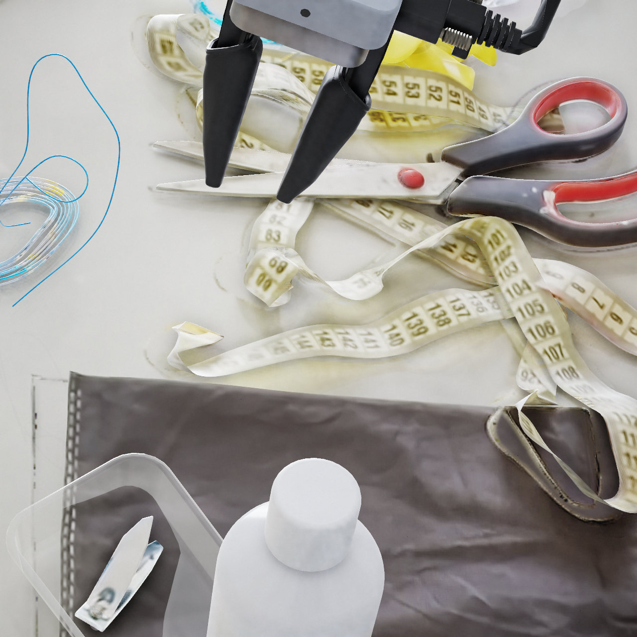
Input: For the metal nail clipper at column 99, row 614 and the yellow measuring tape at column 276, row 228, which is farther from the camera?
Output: yellow measuring tape
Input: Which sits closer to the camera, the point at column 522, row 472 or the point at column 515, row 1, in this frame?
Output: point at column 522, row 472
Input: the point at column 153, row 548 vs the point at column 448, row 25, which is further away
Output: point at column 153, row 548
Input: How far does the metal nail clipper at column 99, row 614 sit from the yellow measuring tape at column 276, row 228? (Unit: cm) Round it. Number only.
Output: 21
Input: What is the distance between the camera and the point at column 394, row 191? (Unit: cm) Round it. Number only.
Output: 84
